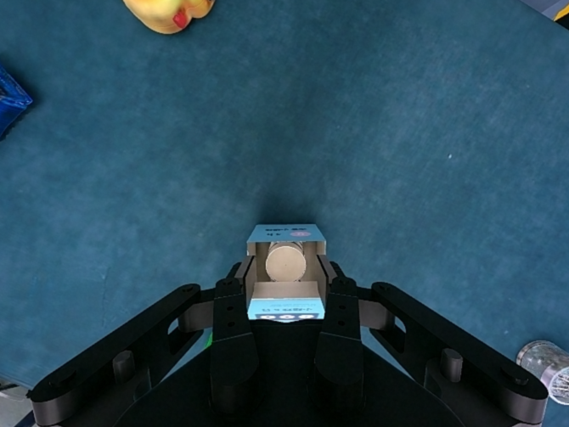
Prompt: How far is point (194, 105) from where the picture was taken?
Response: 0.237 m

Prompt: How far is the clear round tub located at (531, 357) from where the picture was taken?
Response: 0.278 m

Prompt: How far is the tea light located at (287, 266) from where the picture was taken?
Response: 0.200 m

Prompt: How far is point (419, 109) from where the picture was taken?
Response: 0.237 m

